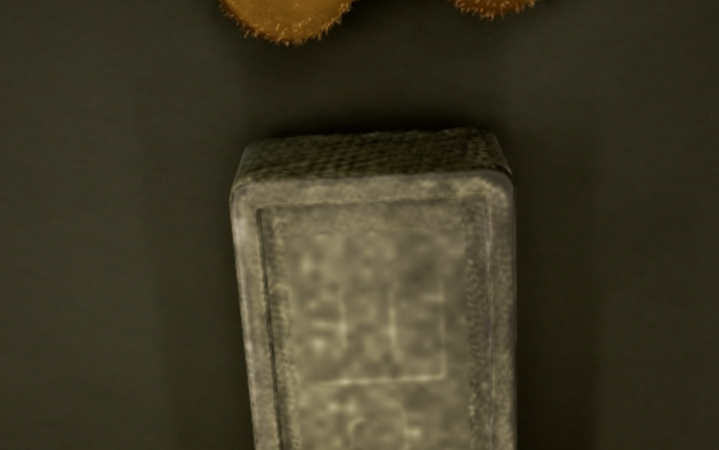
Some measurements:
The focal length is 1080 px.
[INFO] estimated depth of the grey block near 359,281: 20cm
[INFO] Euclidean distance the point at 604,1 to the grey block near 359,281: 7cm
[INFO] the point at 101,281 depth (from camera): 23cm
